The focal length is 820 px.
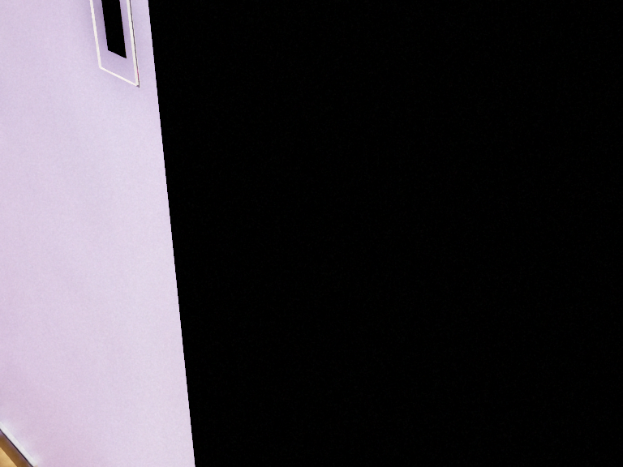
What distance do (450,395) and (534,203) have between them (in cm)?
18.4

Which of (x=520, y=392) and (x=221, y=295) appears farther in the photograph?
(x=221, y=295)

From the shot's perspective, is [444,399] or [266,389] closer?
[444,399]

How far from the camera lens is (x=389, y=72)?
1.745ft

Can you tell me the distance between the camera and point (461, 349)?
577 millimetres

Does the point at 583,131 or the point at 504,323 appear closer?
the point at 583,131

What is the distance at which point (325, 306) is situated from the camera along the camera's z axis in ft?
2.234

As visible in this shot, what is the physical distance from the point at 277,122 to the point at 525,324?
24.5cm

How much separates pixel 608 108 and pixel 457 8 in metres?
0.107

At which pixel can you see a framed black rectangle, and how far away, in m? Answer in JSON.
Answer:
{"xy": [115, 30], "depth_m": 0.873}

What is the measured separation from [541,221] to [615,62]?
108 millimetres

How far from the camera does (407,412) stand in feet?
2.135

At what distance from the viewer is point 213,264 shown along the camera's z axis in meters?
0.793

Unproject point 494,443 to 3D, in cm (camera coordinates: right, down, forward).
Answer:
(13.0, 15.0, 58.8)

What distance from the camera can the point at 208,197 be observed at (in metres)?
0.756

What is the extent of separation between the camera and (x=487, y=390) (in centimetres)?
57.3

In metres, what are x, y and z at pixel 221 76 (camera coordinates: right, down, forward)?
(-0.073, -0.128, 0.671)

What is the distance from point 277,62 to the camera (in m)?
0.612
